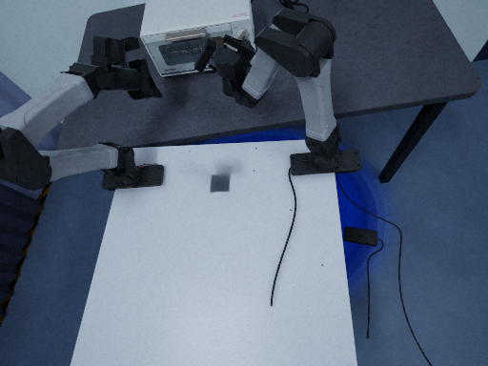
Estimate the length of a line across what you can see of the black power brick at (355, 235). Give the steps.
Physical span ≈ 16.1 cm
Opposite edges: (344, 233), (377, 239)
Span in pixels = √((377 − 344)² + (239 − 233)²) = 34 px
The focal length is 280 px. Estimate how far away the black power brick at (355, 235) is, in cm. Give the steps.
Depth = focal length × physical span ÷ span in pixels = 280 × 16.1 ÷ 34 = 132.6 cm
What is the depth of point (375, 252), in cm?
142.7
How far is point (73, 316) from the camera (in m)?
1.511
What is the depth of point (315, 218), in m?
0.776
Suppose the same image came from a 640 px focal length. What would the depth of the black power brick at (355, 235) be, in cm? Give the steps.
Depth = focal length × physical span ÷ span in pixels = 640 × 16.1 ÷ 34 = 303.1 cm
